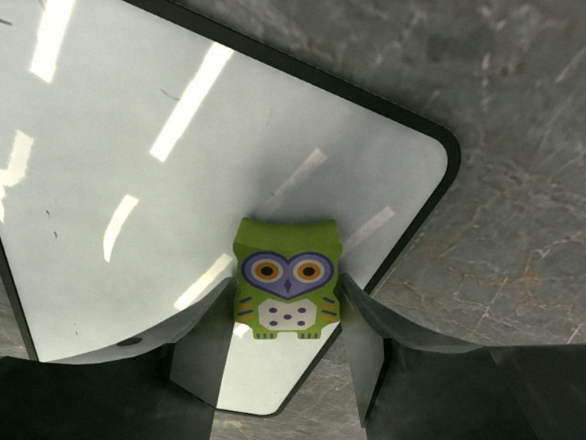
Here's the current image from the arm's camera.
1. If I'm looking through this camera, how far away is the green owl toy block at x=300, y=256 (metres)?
Somewhere near 0.112 m.
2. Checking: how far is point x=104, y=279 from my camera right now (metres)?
It's about 0.157 m away.
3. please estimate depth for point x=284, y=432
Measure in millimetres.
286 mm.
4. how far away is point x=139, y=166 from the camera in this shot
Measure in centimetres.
11.8 cm from the camera.
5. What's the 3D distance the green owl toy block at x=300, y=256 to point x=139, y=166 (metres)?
About 0.084 m apart.
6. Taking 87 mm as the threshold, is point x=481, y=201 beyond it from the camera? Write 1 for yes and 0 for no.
1
